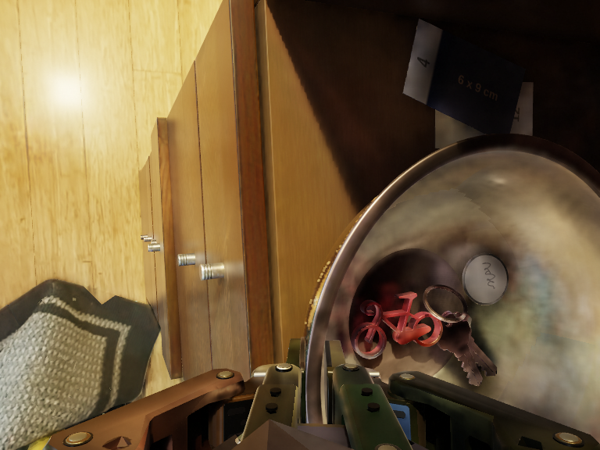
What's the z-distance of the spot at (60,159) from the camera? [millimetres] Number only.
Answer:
1192
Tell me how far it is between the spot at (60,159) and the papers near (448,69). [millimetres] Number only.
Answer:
1166
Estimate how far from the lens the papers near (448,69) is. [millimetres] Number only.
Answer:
303
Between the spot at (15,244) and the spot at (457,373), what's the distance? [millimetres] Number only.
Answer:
1218
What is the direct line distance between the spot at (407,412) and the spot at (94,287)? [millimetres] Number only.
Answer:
1252
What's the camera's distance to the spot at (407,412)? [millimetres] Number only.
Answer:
133
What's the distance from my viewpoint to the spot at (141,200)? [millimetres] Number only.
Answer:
1211
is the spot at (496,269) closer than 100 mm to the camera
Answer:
no
